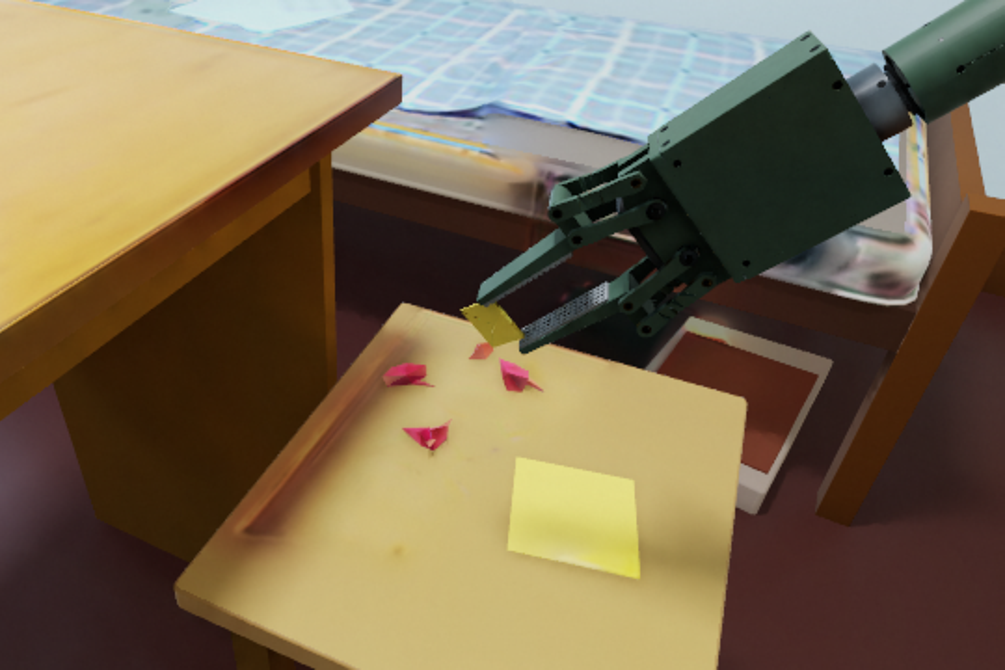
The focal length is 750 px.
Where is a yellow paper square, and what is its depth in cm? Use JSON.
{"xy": [566, 510], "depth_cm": 61.0}
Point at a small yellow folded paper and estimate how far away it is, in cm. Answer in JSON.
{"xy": [495, 319], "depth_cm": 49.9}
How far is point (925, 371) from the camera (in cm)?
103.6
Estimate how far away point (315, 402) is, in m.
0.79
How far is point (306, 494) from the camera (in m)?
0.62
